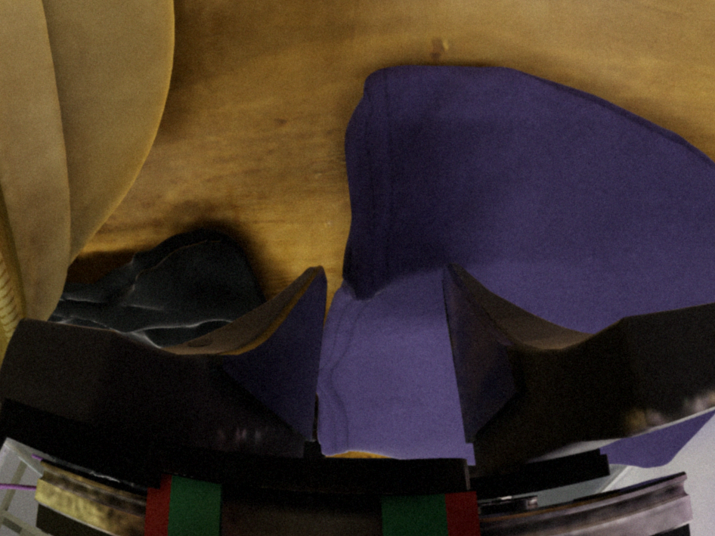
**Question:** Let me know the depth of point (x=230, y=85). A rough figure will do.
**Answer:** Maybe 6 inches.

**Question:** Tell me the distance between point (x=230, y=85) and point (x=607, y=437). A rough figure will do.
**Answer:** approx 6 inches

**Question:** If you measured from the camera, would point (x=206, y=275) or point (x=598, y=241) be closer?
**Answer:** It looks like point (x=598, y=241) is nearer.

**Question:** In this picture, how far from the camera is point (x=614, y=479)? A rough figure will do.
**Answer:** 16 inches or so.

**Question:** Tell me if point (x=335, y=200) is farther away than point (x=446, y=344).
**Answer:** No

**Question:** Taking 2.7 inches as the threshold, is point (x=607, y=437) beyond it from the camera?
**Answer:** No

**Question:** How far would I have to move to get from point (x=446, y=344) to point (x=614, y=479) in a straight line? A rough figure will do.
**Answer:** ~17 inches

